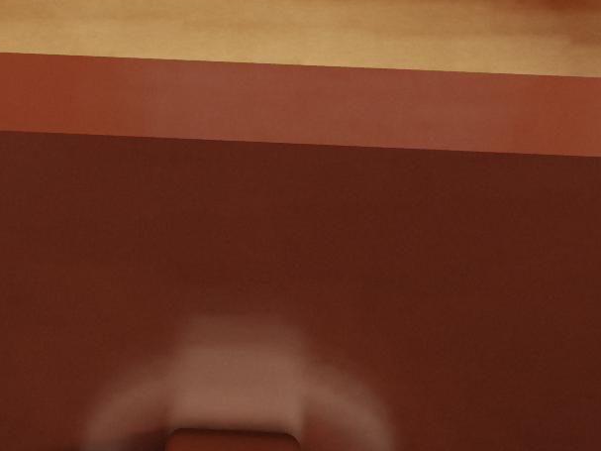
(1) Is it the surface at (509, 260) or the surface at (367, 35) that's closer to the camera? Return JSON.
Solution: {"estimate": "surface at (509, 260)"}
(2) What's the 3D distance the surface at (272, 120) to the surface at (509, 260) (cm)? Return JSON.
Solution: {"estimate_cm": 2.3}
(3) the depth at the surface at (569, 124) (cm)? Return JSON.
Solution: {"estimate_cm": 7.3}
